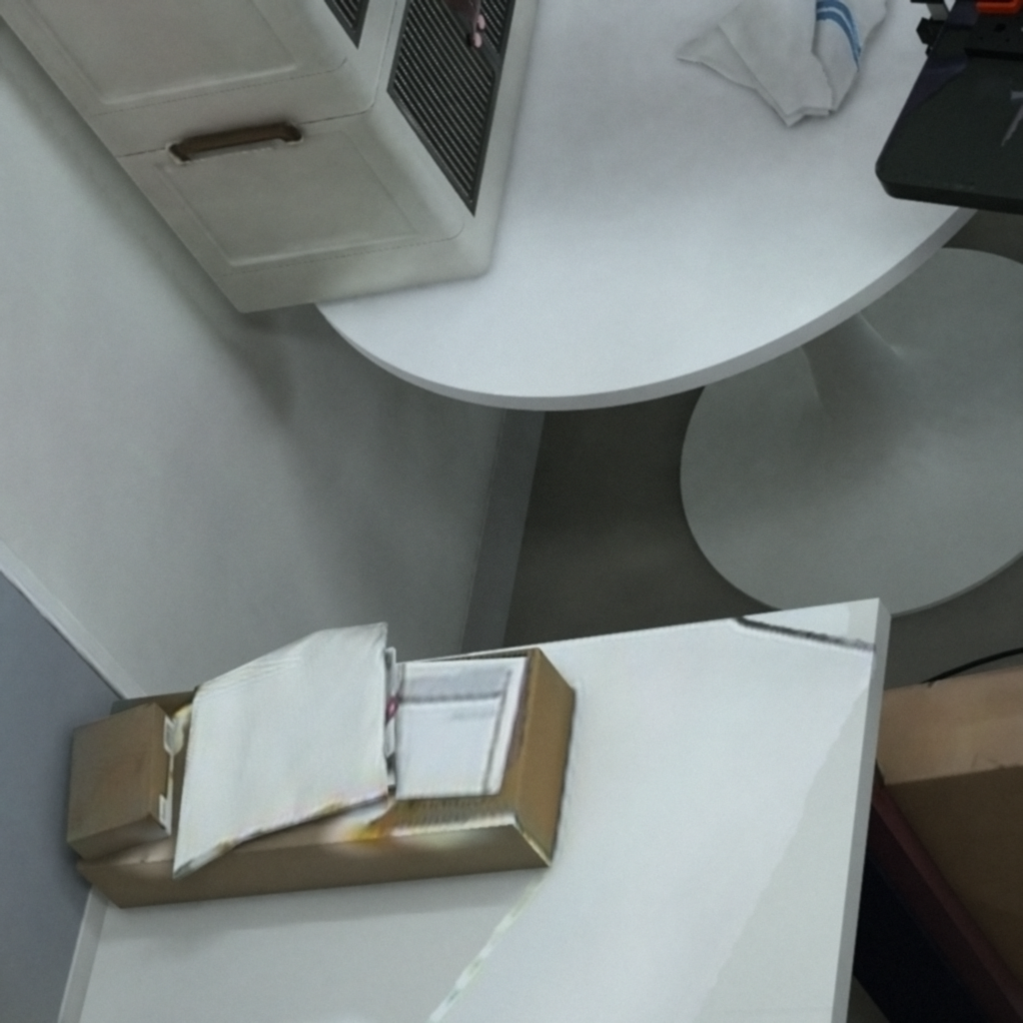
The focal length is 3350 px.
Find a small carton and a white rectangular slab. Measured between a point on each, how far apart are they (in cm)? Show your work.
Small carton: at (105, 804), depth: about 305.2 cm
White rectangular slab: at (469, 743), depth: about 296.4 cm
Difference across the image: about 33.9 cm
Depth difference = 305.2 - 296.4 = 8.8 cm
Straight-line distance = sqrt(difference across the image^2 + depth difference^2) = sqrt(33.9^2 + 8.8^2) = 35.0 cm
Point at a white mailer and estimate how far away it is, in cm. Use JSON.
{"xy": [332, 752], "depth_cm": 300.9}
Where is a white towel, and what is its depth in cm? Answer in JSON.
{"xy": [743, 44], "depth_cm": 340.0}
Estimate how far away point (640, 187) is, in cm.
339.4
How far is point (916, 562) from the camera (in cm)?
391.0
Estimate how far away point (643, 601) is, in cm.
406.8
